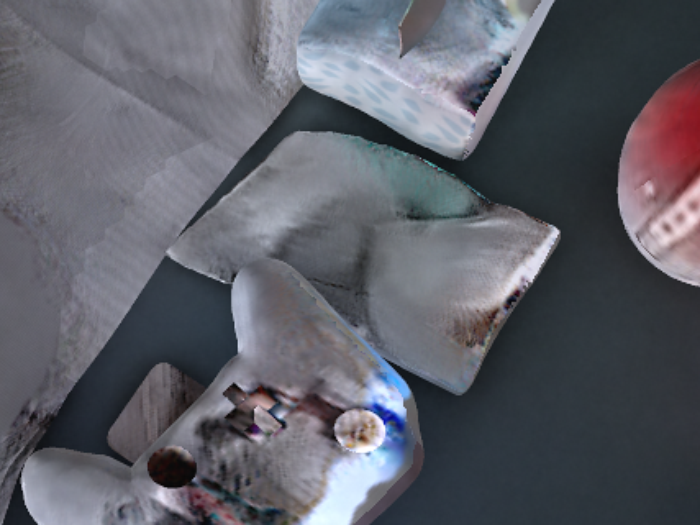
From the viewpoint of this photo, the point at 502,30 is 445 mm away.
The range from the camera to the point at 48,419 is 460 mm.
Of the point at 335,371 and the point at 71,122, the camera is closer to the point at 335,371.
